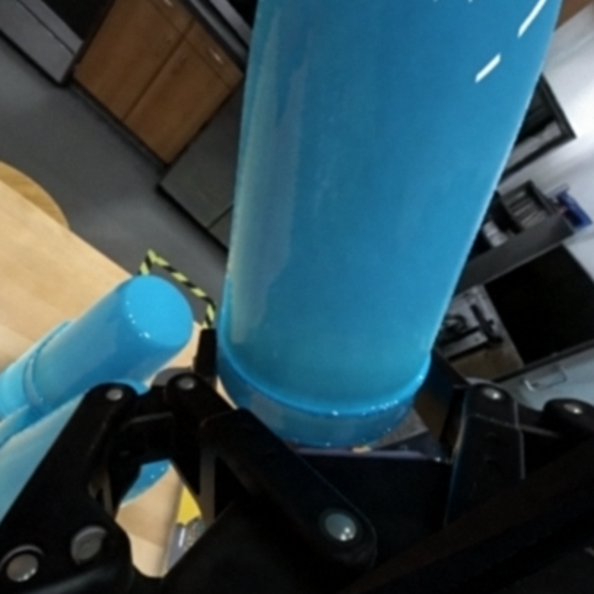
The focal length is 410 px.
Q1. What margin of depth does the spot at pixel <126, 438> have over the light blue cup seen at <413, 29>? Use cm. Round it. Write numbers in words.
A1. three centimetres

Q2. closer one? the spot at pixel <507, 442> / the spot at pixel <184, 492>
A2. the spot at pixel <507, 442>

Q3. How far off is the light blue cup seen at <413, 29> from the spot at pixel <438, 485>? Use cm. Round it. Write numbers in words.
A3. eight centimetres

